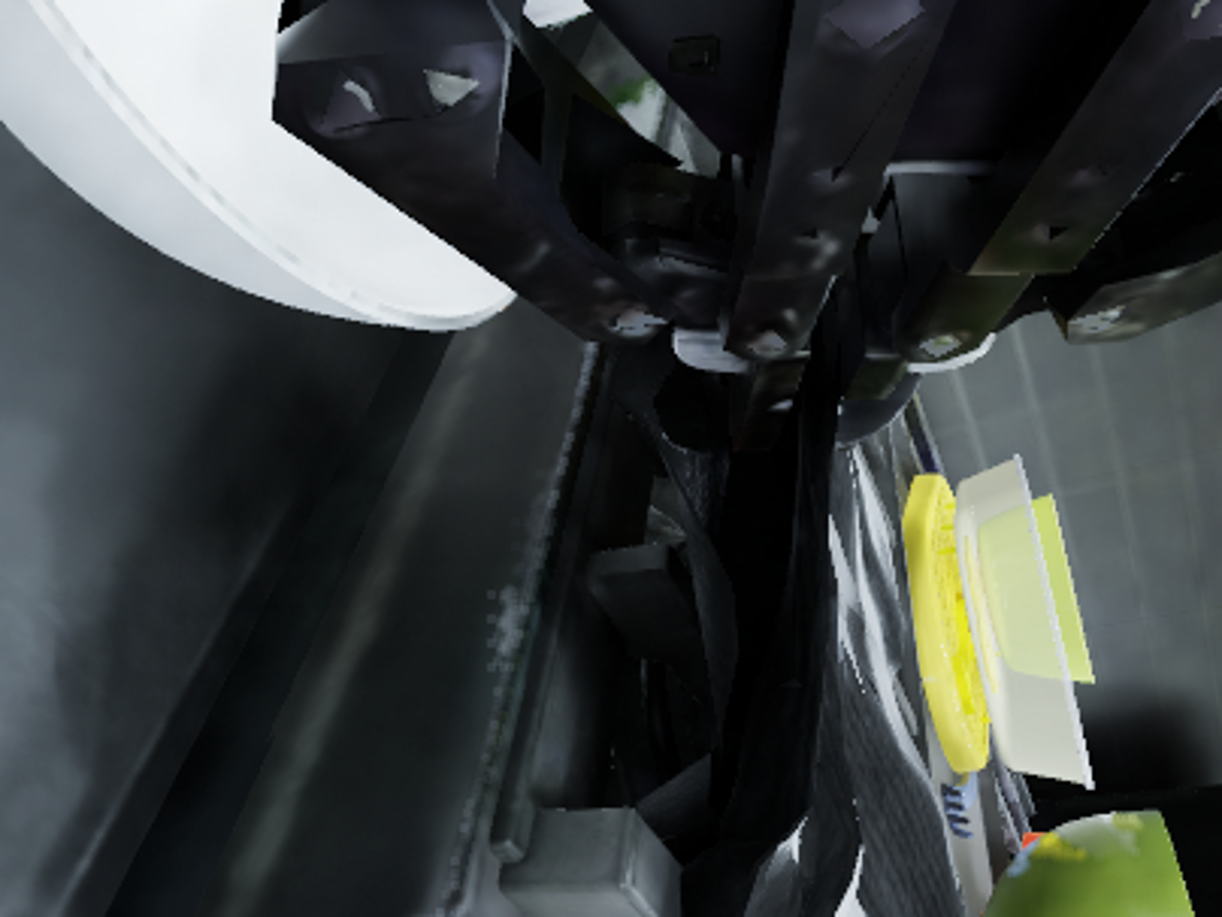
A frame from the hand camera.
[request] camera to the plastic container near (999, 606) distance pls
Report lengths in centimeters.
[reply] 46.9 centimeters
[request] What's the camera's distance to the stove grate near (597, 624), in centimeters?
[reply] 19.3 centimeters
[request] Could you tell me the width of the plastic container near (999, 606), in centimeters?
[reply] 4.2 centimeters
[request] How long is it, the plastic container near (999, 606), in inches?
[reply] 6.9 inches
